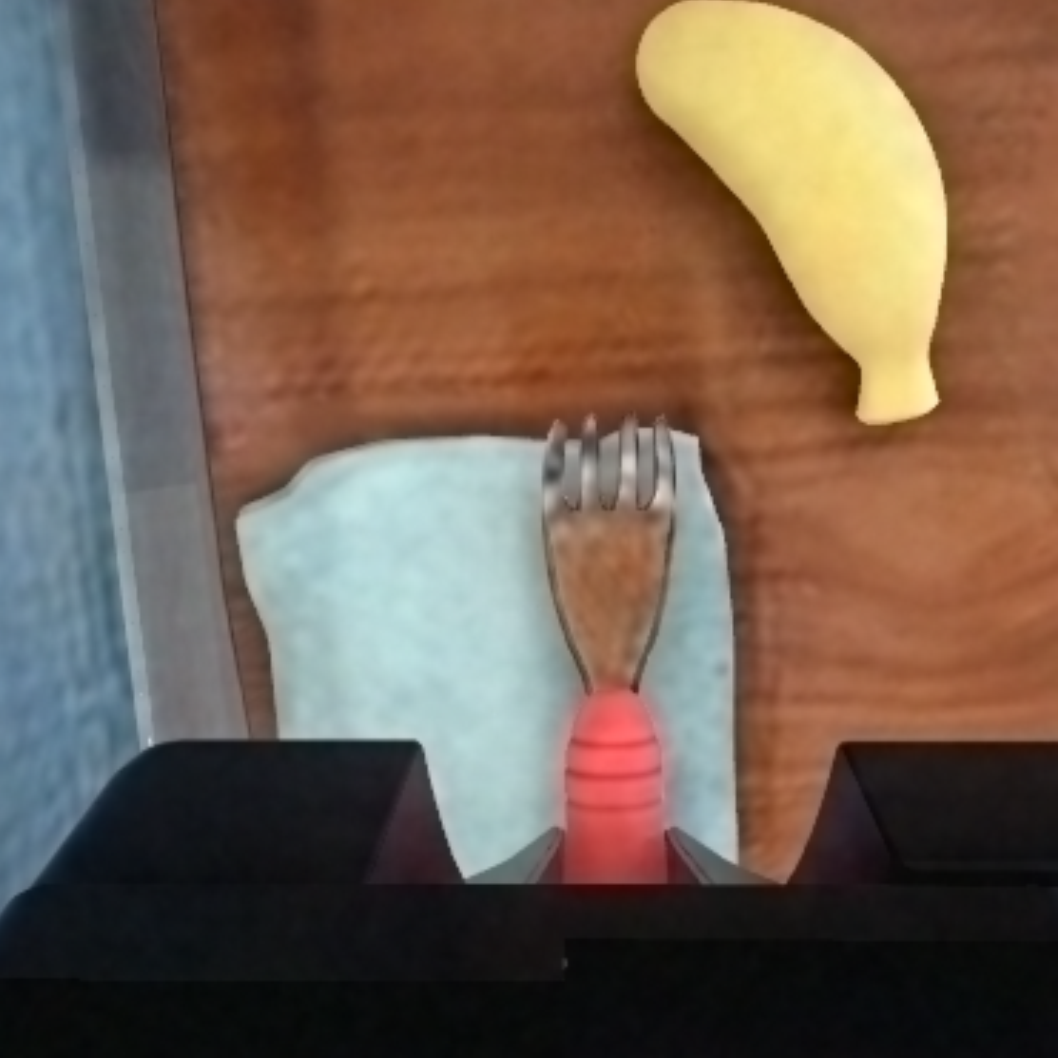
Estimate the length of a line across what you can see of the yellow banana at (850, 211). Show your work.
Physical span ≈ 7.6 cm
Edges: (709, 0), (932, 332)
Span in the image = √((932 − 709)² + (332 − 0)²) = 400 px
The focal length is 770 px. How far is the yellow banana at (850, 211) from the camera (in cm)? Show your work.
Depth = focal length × physical span / span in the image = 770 × 7.6 / 400 = 14.6 cm
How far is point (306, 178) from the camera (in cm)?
16.9
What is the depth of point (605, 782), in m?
0.14
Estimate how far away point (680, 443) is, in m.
0.16
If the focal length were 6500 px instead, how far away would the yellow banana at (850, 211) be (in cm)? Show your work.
Depth = focal length × physical span / span in the image = 6500 × 7.6 / 400 = 123.5 cm
